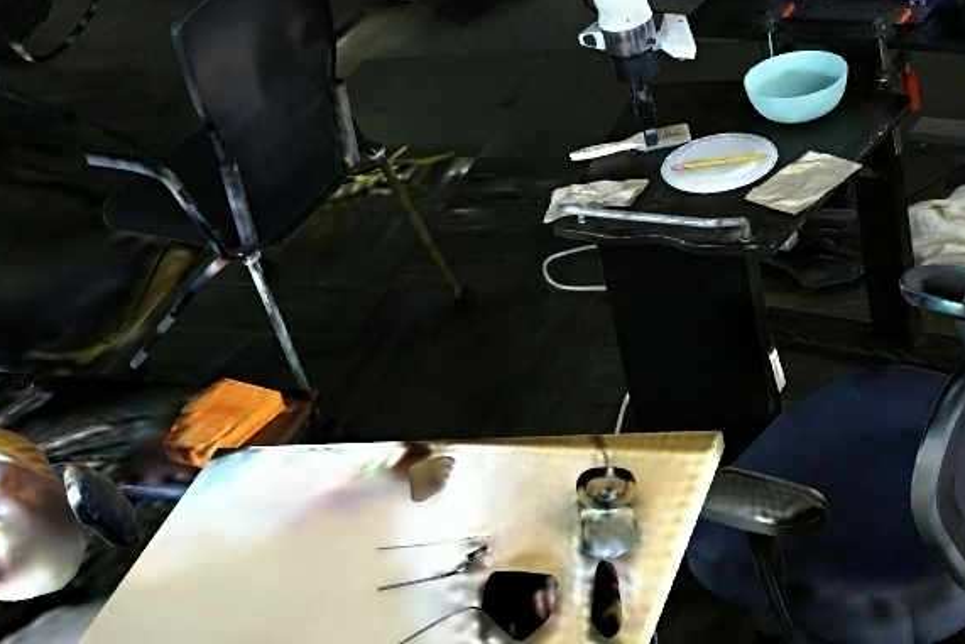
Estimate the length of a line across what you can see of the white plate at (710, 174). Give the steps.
True span ≈ 19.0 cm
Edge pixels: (662, 163), (775, 163)
Apparent span = 775 − 662 = 113 px
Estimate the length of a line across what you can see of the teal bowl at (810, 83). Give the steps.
True span ≈ 17.2 cm
Edge pixels: (745, 87), (845, 87)
Apparent span = 845 − 745 = 100 px
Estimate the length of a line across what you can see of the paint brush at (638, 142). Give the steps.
True span ≈ 20.4 cm
Edge pixels: (571, 157), (689, 132)
Apparent span = √((689 − 571)² + (157 − 132)²) = 121 px
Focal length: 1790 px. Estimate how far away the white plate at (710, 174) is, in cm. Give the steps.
Depth = focal length × true span / apparent span = 1790 × 19.0 / 113 = 301.0 cm
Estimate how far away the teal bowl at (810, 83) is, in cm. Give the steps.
Depth = focal length × true span / apparent span = 1790 × 17.2 / 100 = 307.9 cm
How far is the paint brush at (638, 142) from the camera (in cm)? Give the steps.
Depth = focal length × true span / apparent span = 1790 × 20.4 / 121 = 301.8 cm
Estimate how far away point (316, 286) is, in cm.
435.6
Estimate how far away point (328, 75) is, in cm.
380.8
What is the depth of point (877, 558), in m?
2.435
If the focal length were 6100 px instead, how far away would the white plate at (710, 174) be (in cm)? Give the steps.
Depth = focal length × true span / apparent span = 6100 × 19.0 / 113 = 1025.7 cm
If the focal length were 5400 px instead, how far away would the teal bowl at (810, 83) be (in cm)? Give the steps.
Depth = focal length × true span / apparent span = 5400 × 17.2 / 100 = 928.8 cm
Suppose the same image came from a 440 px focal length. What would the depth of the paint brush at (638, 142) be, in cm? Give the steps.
Depth = focal length × true span / apparent span = 440 × 20.4 / 121 = 74.2 cm
